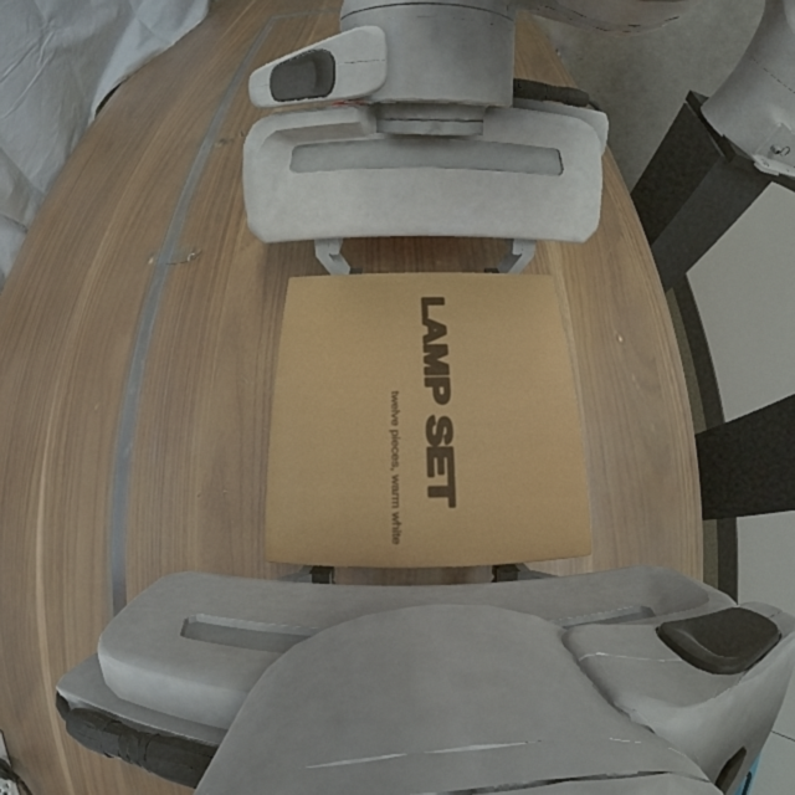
The real-world width of the cardboard box seen at x=388, y=475 is close to 0.15 metres.
Along the camera's viewing axis, the cardboard box seen at x=388, y=475 is 0.18 metres out.
